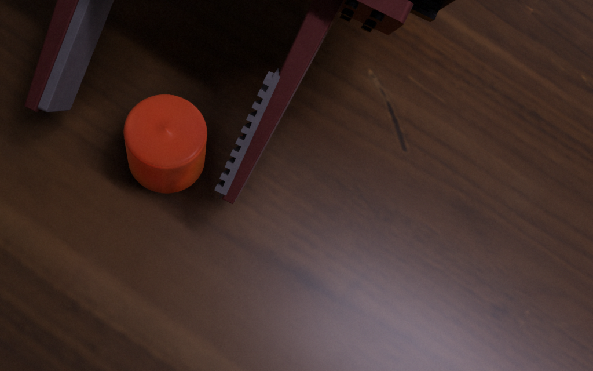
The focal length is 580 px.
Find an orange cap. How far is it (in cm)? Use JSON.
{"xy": [175, 149], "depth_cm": 18.8}
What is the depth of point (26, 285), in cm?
18.9
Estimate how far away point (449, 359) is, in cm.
20.8
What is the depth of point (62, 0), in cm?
17.3
